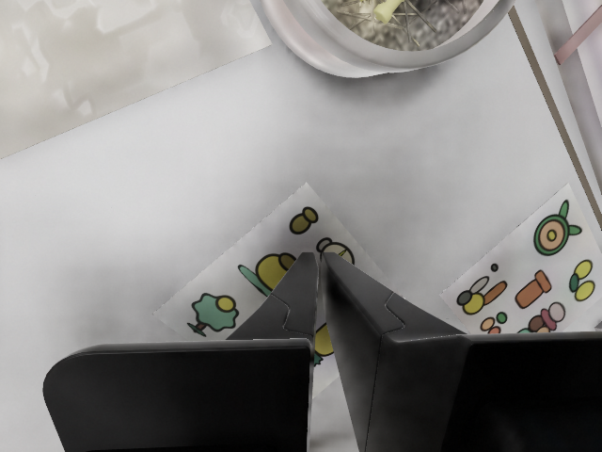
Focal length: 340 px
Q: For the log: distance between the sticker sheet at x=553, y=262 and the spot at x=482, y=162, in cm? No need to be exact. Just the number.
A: 6
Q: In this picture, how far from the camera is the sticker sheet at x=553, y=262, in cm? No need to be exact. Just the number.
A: 15
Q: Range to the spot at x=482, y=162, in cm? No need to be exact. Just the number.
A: 12
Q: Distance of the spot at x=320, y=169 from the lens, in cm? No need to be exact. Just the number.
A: 11
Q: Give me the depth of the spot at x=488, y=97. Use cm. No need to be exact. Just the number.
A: 12
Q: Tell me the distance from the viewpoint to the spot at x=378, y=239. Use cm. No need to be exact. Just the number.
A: 13
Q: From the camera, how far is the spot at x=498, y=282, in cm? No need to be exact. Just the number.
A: 14
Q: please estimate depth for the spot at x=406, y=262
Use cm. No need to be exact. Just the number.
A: 13
